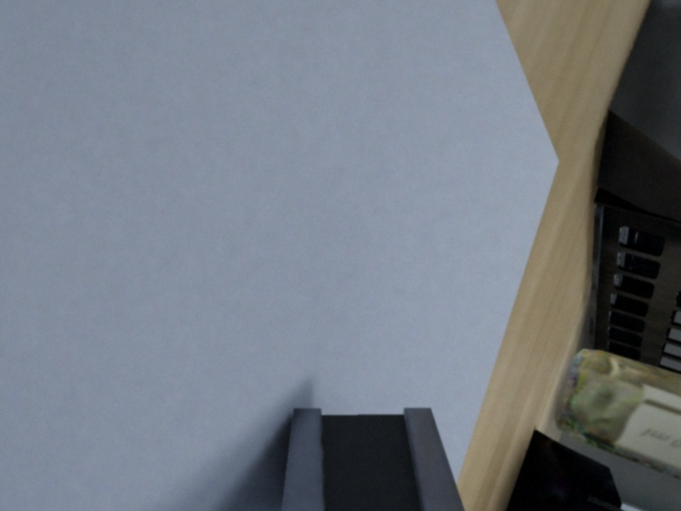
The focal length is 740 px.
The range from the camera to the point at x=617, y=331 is 60.0 cm.
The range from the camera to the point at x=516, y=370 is 31.5 cm.
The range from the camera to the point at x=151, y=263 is 7.8 cm.
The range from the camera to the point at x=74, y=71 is 6.2 cm.
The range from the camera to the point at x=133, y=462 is 8.4 cm.
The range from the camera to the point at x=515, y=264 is 24.3 cm.
